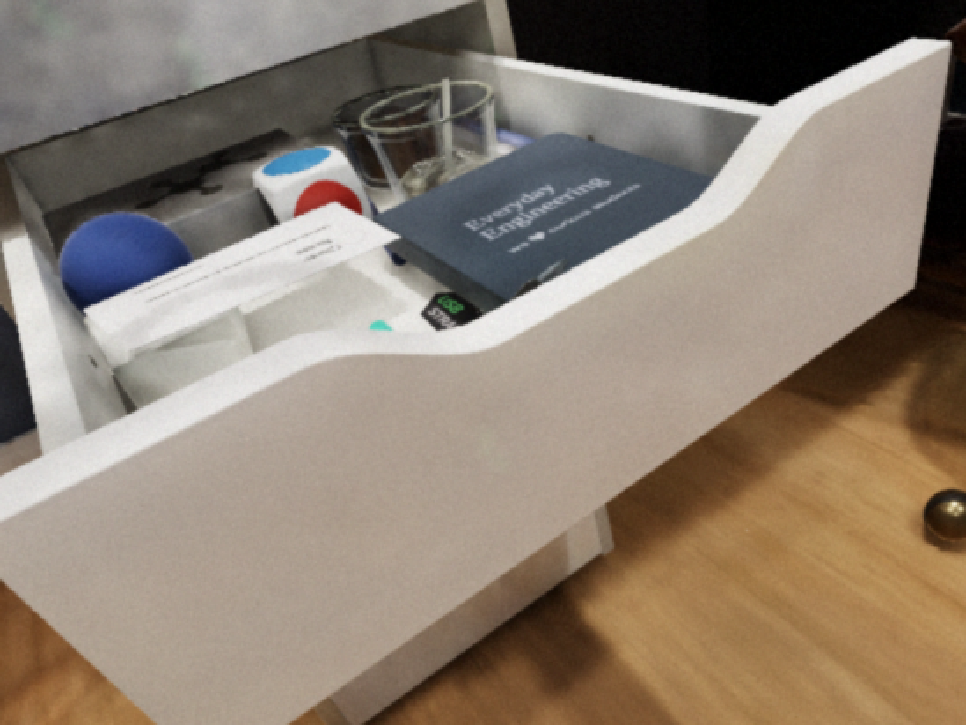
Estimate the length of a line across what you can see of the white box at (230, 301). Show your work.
Real size ≈ 13.8 cm
Endpoints: (105, 362), (383, 228)
Size in pixels = √((383 − 105)² + (362 − 228)²) = 309 px
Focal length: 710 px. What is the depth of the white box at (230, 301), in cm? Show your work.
Depth = focal length × real size ÷ size in pixels = 710 × 13.8 ÷ 309 = 31.7 cm
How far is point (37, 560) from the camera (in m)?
0.147
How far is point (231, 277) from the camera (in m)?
0.342
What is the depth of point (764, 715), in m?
0.676
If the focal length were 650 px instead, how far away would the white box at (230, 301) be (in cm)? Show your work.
Depth = focal length × real size ÷ size in pixels = 650 × 13.8 ÷ 309 = 29.0 cm
